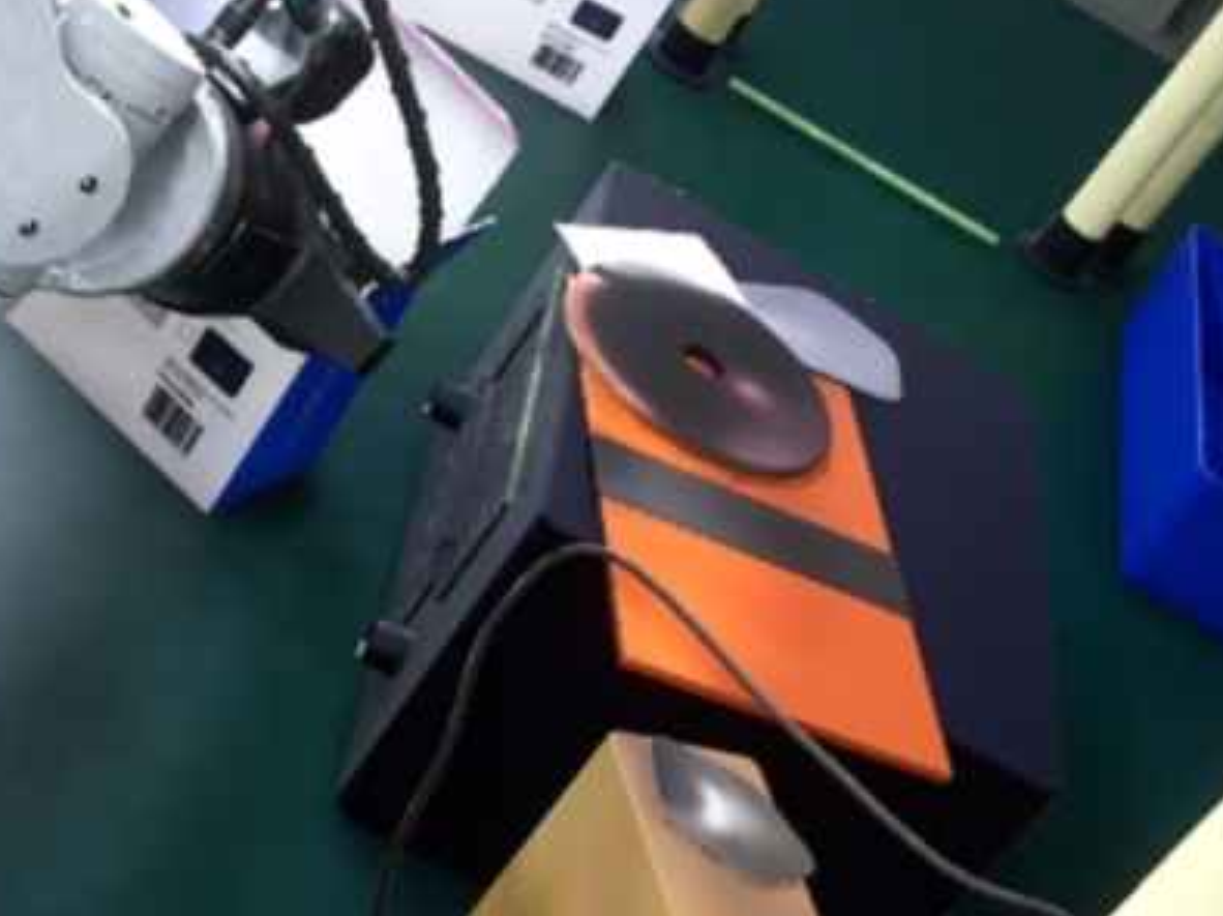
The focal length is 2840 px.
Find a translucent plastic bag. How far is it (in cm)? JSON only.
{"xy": [855, 361], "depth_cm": 111.6}
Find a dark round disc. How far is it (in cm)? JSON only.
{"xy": [771, 402], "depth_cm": 104.1}
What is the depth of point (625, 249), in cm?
109.1
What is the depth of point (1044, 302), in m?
1.635
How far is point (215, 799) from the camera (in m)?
0.989
